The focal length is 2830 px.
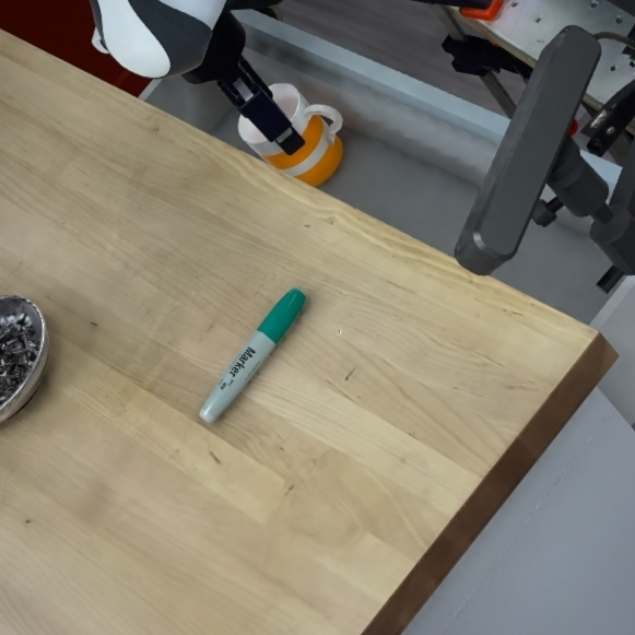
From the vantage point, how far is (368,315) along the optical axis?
2382 mm

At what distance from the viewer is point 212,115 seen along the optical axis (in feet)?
9.472

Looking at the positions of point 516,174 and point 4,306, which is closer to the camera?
point 516,174

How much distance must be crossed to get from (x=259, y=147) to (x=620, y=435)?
0.552 meters

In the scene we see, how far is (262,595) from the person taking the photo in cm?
226.3

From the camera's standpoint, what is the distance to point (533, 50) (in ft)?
8.476

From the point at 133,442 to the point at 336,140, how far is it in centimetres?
45.2

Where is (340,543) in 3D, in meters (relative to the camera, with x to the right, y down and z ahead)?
(0.018, 0.180, 2.249)

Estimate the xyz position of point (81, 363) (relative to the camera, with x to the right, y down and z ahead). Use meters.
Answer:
(-0.212, 0.041, 2.547)

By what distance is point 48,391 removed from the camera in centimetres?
254.9

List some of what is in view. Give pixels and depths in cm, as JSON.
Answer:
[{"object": "marker", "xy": [214, 402], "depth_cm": 239.7}]

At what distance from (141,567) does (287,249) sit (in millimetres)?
321

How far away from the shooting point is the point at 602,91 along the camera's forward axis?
2.504 metres

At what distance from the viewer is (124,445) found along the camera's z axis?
8.050 ft

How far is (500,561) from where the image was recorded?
2300 millimetres

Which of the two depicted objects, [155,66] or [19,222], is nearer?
[155,66]

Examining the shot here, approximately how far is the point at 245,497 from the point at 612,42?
54.8cm

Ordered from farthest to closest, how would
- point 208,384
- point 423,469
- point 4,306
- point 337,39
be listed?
point 337,39 → point 4,306 → point 208,384 → point 423,469
